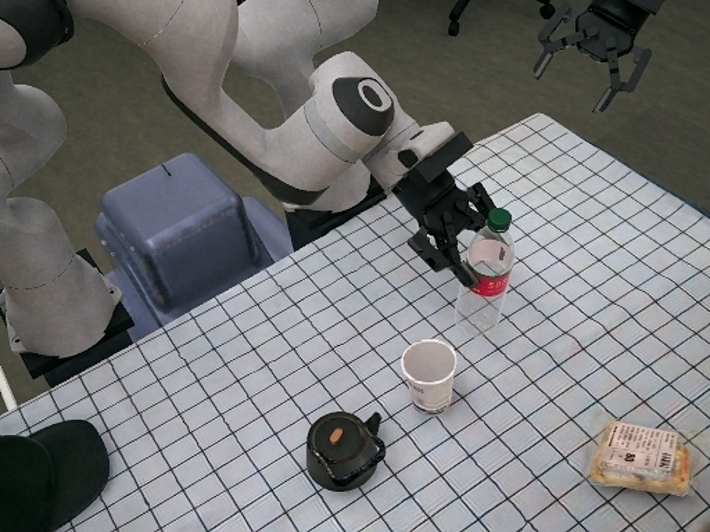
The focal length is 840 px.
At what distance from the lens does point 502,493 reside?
3.476 ft

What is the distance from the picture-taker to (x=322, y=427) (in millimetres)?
1095

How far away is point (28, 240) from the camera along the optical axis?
3.738 feet

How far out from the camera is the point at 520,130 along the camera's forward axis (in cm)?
156.0

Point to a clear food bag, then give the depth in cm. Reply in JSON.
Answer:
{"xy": [644, 448], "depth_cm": 103.8}

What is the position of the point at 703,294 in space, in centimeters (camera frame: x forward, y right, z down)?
(124.5, 51.8, 4.2)

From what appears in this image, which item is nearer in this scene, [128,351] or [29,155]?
[29,155]

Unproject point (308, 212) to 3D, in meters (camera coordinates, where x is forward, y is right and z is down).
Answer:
(1.444, -0.080, -0.092)

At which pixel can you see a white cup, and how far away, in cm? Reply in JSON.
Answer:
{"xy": [434, 374], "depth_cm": 116.8}

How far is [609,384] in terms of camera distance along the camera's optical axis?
1155 millimetres

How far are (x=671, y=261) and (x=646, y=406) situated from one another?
0.922ft

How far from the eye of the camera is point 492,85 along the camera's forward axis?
9.672 ft

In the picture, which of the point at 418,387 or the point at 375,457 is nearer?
the point at 375,457

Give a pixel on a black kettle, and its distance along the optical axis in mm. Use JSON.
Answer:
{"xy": [343, 473], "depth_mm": 1061}

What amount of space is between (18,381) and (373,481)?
148.0 cm

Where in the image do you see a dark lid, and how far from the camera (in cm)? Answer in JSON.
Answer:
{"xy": [344, 442], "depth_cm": 107.4}

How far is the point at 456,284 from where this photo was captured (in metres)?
1.314

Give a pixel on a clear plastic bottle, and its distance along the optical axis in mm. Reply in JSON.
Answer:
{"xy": [498, 254], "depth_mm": 1052}

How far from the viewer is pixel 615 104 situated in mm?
2793

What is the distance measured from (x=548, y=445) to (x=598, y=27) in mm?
557

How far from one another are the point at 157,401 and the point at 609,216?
30.55 inches
